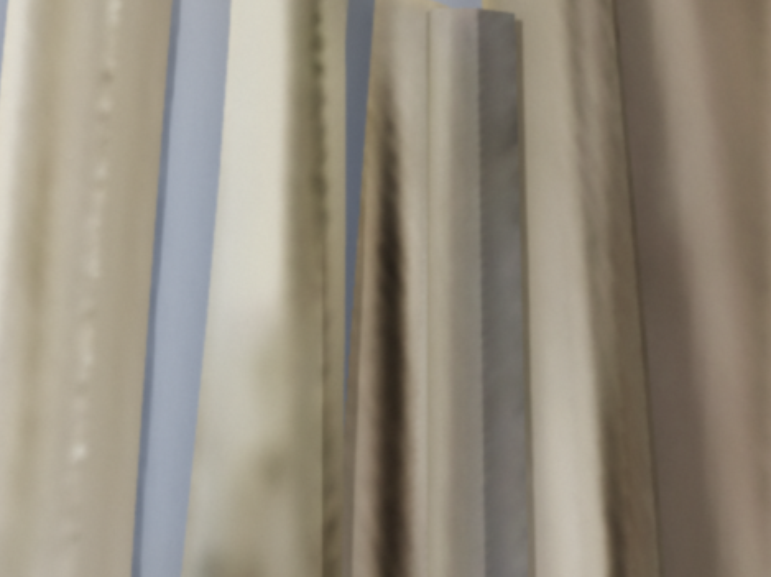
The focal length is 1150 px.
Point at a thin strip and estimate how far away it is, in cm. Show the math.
Location: (459, 281)
Endpoints: (427, 347), (522, 347)
Size in the image = 522 − 427 = 95 px
Physical size ≈ 1.1 cm
Distance from the camera = focal length × physical size / size in the image = 1150 × 1.1 / 95 = 13.3 cm
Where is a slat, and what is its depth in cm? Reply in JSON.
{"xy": [393, 267], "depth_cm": 13.1}
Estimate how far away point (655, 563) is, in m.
0.117
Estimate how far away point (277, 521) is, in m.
0.120
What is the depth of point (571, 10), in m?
0.135
